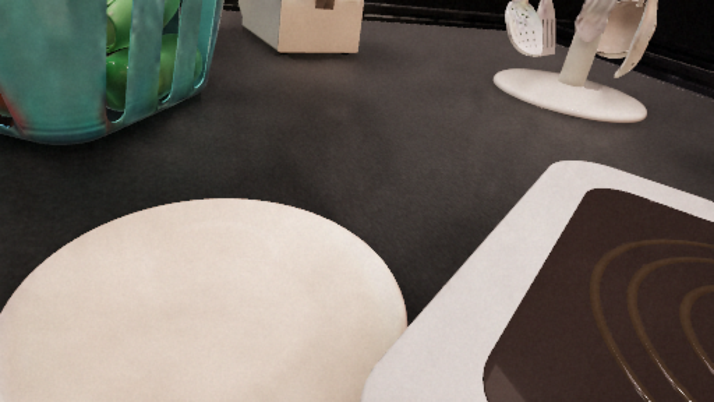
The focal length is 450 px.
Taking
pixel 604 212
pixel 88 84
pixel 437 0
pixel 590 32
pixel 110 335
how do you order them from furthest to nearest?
pixel 437 0 → pixel 590 32 → pixel 88 84 → pixel 604 212 → pixel 110 335

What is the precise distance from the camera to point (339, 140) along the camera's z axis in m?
0.240

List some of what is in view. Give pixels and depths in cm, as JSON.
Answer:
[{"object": "kitchen utensil", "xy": [631, 59], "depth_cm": 33.6}, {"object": "utensil stand", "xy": [555, 92], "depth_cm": 35.3}, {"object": "slotted skimmer", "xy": [532, 41], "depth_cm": 36.6}]

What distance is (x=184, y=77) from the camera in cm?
23.4

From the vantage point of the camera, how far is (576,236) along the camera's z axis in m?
0.120

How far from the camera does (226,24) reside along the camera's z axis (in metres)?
0.445

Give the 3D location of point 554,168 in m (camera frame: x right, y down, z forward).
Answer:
(0.069, -0.011, 0.158)

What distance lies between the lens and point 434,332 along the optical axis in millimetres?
84

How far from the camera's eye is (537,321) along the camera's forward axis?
90 millimetres

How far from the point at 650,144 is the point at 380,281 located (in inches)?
10.34

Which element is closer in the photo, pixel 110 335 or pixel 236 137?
pixel 110 335

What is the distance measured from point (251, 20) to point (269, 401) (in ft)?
1.224

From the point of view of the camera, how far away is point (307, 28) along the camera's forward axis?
36.4 centimetres

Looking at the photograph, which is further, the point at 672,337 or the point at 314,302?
the point at 314,302

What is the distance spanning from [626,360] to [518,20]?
1.082 ft

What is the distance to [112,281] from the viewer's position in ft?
0.407

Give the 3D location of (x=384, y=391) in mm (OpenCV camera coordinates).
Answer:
(4, 30, 72)
